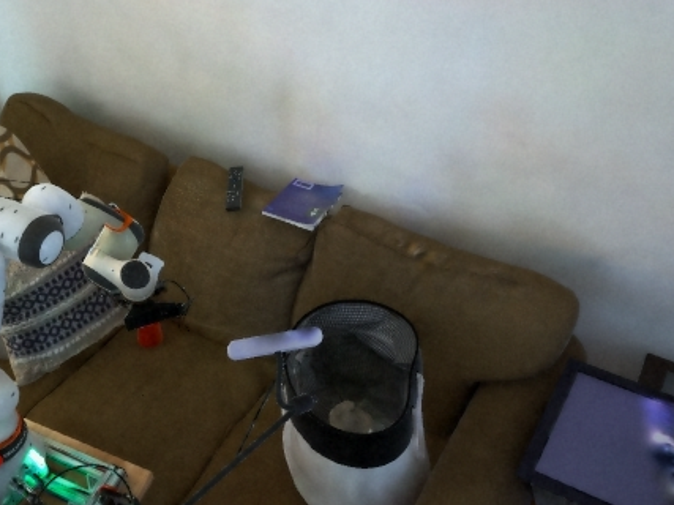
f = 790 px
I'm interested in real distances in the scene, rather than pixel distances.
[request] distance between pixel x=130, y=313 and pixel x=179, y=467?
[reply] approx. 0.46 m
[request] distance between pixel x=254, y=112 and pixel x=439, y=308?
[reply] approx. 0.79 m
[request] distance between pixel x=381, y=130 and pixel x=452, y=299?
[reply] approx. 0.49 m
[request] Which is the closer of the two, pixel x=624, y=32 or pixel x=381, y=130?
[reply] pixel x=624, y=32
[request] How far away from the viewer does pixel x=130, y=313 sit?
[reply] approx. 1.96 m
[request] Depth to pixel x=452, y=299, please.
[reply] approx. 2.00 m
